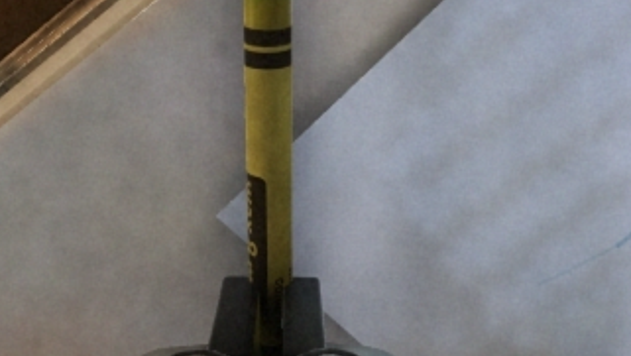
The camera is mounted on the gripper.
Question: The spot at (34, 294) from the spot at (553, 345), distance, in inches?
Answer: 4.6 inches

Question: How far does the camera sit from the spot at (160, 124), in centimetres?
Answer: 19.0 centimetres

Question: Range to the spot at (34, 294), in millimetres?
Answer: 204 millimetres

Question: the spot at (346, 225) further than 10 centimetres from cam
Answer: Yes

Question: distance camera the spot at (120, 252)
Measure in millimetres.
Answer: 201 millimetres

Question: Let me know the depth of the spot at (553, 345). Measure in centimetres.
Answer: 21.1 centimetres

